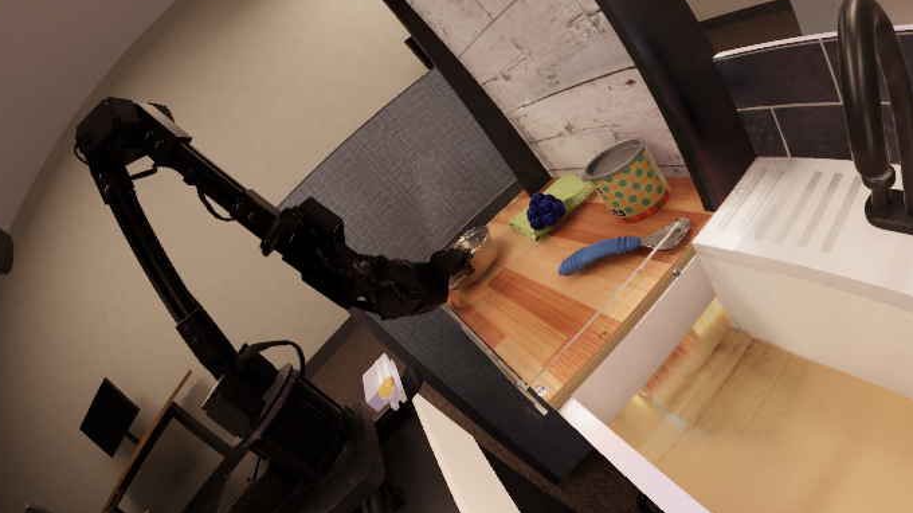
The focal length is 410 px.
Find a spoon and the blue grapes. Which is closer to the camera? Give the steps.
Spoon: pixel (582, 258), depth ≈ 34.2 cm
Blue grapes: pixel (552, 211), depth ≈ 43.5 cm
Depths: 34.2 < 43.5
Closer to the camera: spoon
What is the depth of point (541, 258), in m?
0.427
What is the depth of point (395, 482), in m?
0.384
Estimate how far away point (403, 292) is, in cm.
34.6
